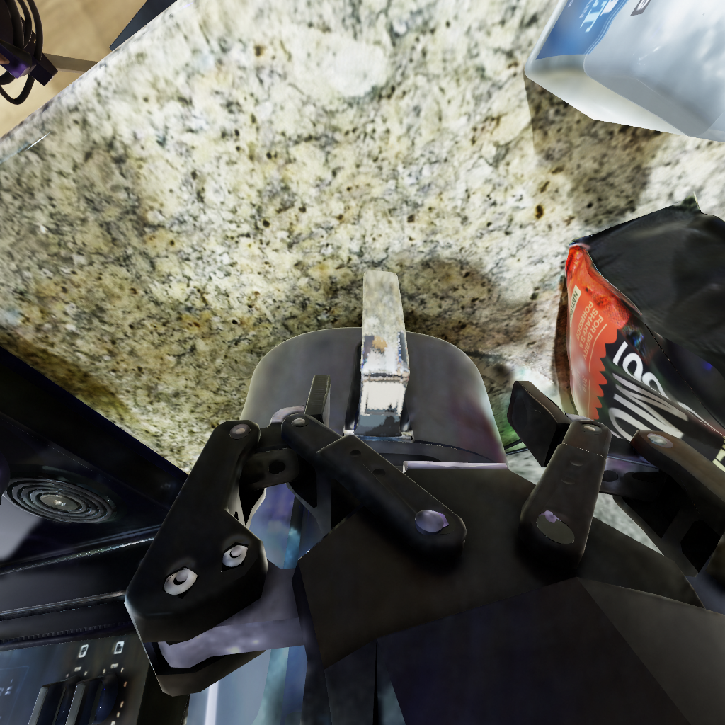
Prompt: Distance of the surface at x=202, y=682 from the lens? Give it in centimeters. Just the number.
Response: 6.5

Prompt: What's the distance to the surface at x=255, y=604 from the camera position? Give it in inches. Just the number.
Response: 2.5

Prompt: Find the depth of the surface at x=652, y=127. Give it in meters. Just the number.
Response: 0.190

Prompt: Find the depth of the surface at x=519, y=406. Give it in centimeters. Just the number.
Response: 14.9

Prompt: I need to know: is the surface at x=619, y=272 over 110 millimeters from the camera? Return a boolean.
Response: true

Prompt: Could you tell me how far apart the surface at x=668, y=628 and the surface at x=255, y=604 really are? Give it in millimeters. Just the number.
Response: 64

